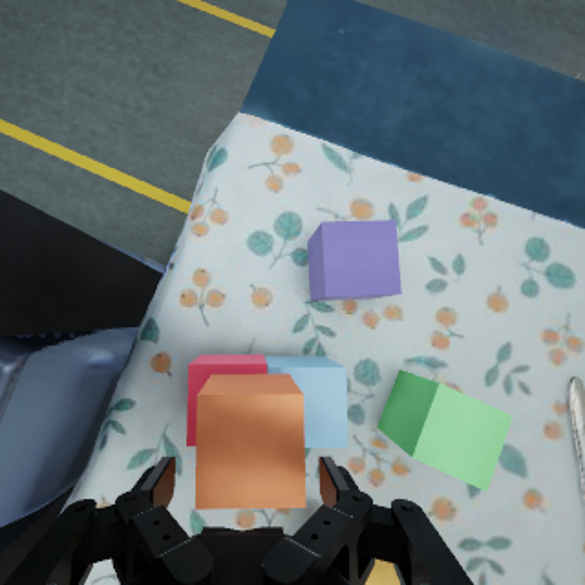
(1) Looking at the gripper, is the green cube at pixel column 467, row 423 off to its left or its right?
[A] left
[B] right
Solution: [B]
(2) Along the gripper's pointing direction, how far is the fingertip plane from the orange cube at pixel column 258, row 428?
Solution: 0.007 m
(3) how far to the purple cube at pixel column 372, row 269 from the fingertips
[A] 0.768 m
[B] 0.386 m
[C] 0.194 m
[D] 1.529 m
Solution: [C]
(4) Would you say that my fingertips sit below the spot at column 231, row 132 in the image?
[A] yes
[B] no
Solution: [A]
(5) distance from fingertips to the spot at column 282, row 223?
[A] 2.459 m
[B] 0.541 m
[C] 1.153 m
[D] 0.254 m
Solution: [D]
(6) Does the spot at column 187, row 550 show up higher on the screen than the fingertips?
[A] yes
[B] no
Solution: [B]
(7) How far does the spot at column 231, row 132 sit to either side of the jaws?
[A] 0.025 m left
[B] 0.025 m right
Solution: [A]
